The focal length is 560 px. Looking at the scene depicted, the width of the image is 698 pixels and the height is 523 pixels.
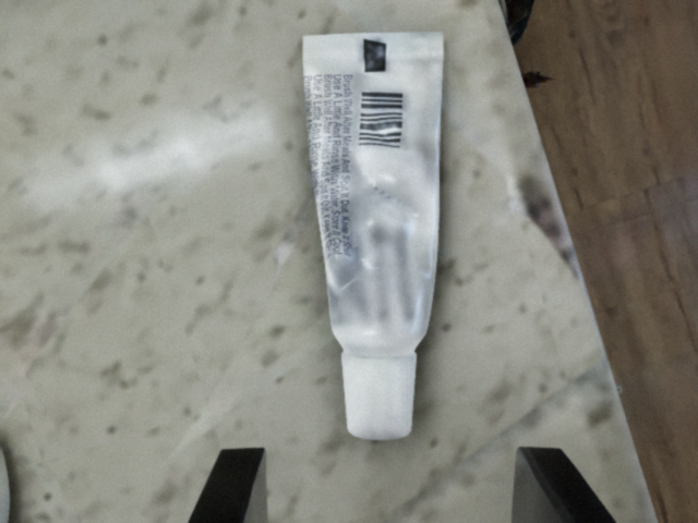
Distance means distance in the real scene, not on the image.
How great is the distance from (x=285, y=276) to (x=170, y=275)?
0.031m

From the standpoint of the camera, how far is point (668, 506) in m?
1.002

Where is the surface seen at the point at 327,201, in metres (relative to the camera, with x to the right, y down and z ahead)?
(-0.005, -0.015, 0.137)

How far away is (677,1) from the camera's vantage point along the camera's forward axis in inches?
39.24

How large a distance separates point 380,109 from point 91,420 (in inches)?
4.45

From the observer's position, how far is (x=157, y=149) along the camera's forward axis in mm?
150

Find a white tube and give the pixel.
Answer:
(350, 128)

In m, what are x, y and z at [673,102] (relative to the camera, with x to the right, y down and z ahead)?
(0.580, -0.284, 0.998)

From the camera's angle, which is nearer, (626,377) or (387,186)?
(387,186)

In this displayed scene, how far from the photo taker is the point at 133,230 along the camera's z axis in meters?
0.151

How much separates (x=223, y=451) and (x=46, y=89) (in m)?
0.116

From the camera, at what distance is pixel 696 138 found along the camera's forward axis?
0.998 metres

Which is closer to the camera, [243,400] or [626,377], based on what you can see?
[243,400]

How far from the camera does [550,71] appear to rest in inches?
39.33

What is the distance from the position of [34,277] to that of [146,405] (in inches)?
1.82

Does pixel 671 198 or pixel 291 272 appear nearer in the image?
pixel 291 272

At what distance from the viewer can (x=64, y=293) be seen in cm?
15.1

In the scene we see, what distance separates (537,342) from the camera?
0.150 metres
